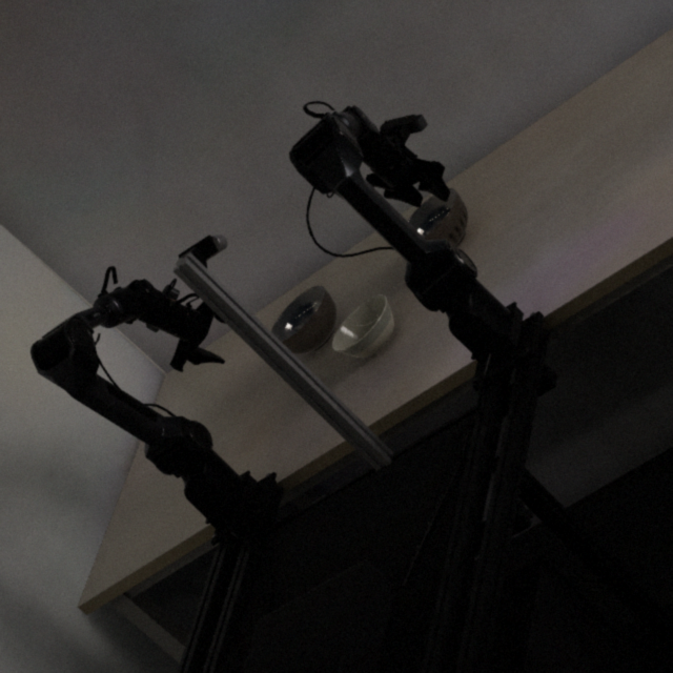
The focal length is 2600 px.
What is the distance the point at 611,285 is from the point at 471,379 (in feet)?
1.12

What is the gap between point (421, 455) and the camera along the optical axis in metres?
4.21

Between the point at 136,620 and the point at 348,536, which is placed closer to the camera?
the point at 348,536

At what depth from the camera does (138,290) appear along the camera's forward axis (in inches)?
177.57

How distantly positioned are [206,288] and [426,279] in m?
0.35

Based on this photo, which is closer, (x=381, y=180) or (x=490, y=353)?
(x=490, y=353)

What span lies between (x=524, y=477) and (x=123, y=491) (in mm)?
1201

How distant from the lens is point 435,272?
4115 mm

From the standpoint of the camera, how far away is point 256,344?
164.95 inches

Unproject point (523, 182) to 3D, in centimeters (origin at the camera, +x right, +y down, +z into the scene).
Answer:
(33.4, -27.6, 466.5)

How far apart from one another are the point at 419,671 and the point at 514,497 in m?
0.32

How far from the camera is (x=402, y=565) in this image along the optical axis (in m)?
3.99

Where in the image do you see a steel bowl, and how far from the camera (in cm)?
(309, 310), 488.8 cm

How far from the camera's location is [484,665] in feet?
11.79

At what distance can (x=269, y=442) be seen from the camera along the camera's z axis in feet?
15.38

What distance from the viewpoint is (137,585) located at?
4809 millimetres

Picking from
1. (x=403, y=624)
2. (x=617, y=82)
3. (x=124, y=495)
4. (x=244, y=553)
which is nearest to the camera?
(x=403, y=624)

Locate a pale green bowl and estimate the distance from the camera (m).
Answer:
[370,319], 4.676 m

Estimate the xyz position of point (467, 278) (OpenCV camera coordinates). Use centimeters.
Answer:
(20.7, -9.2, 411.3)
